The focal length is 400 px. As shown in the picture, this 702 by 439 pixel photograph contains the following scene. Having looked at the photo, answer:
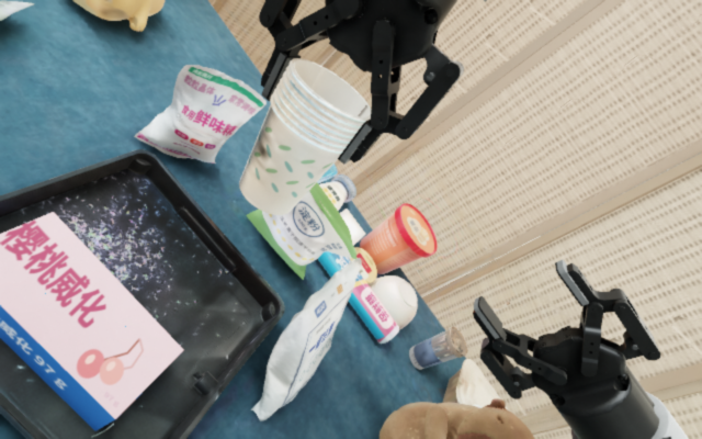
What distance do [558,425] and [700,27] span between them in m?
1.09

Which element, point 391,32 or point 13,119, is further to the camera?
point 13,119

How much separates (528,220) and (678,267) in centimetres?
39.5

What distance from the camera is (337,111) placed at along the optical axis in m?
0.27

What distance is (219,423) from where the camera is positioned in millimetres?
438

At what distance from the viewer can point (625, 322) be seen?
13.07 inches

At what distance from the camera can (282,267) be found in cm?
62.8

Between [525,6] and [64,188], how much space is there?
1300 millimetres

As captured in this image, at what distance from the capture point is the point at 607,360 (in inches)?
13.79

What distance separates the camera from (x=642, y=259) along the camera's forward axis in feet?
3.49

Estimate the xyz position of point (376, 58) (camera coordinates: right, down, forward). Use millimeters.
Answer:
(17, -104, 258)

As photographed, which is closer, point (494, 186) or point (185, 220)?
point (185, 220)

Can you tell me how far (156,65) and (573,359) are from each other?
70.8 cm

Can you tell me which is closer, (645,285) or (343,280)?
(343,280)

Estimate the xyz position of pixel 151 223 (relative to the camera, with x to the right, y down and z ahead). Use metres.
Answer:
(-0.247, 0.005, 0.495)

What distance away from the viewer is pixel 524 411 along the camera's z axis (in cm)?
113.3

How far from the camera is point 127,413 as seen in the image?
37.5 centimetres
